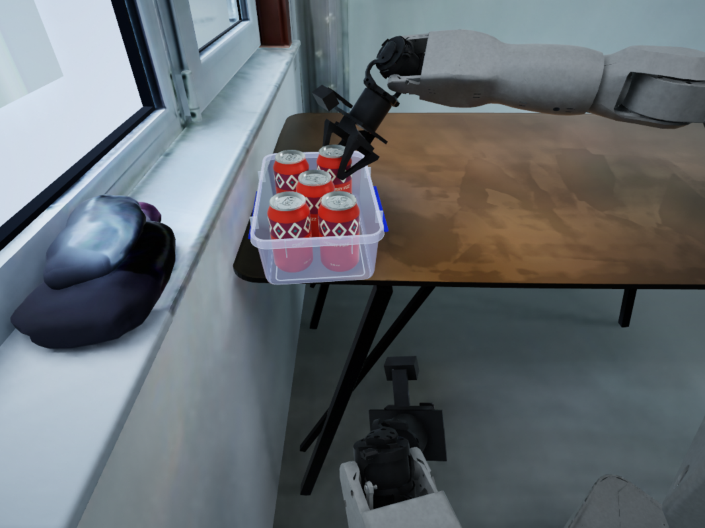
**Question:** Find the distance between the spot at pixel 601,224 and the camera. (in m)
**Answer:** approx. 0.83 m

**Question:** how far away is the spot at pixel 643,479 from the camera in this shot
(in m)
**Answer:** approx. 1.17 m

**Question:** Measure how far the spot at pixel 659,338 and the spot at pixel 353,304 are from each other. (in m)
**Answer:** approx. 1.14 m

**Question:** For this image, determine the depth of the spot at pixel 659,338. (in m)
**Answer:** approx. 1.58 m

**Question:** The spot at pixel 482,402 closer than the spot at pixel 353,336?
**Answer:** yes

**Question:** How far is the spot at pixel 439,330 from where the picture was taken (m)?
**Answer:** approx. 1.61 m

**Question:** Distance of the spot at pixel 353,304 from the lens (m)?
**Answer:** approx. 1.73 m

